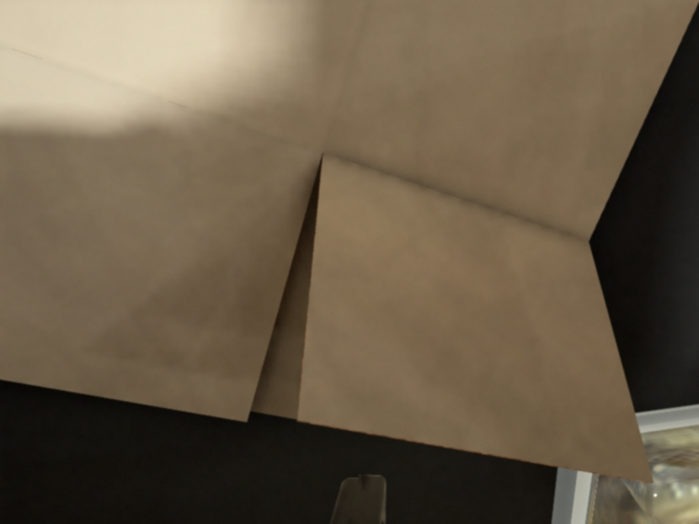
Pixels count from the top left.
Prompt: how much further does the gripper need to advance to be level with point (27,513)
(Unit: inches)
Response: To be level with point (27,513), the gripper must still advance 1.3 inches.

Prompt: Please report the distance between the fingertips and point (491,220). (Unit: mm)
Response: From the end effector fingertips to point (491,220) it is 89 millimeters.

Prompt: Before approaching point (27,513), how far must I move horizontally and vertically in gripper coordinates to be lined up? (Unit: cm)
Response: To line the gripper up with point (27,513) in its own frame, it should move 10.8 centimeters left and 1.6 centimeters down.

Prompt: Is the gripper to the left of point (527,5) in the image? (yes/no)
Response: yes

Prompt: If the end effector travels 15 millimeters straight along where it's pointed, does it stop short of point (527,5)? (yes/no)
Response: yes

